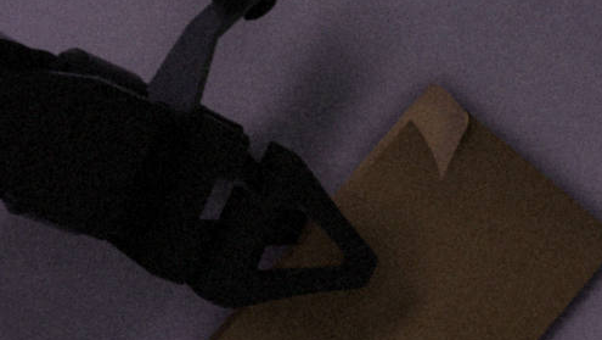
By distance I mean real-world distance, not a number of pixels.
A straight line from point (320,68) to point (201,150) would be 15 cm long.
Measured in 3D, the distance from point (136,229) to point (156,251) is 2 cm.
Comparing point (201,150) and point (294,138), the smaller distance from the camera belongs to point (201,150).
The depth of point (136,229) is 70 cm.
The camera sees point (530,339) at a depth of 78 cm.
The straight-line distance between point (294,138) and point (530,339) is 14 cm.
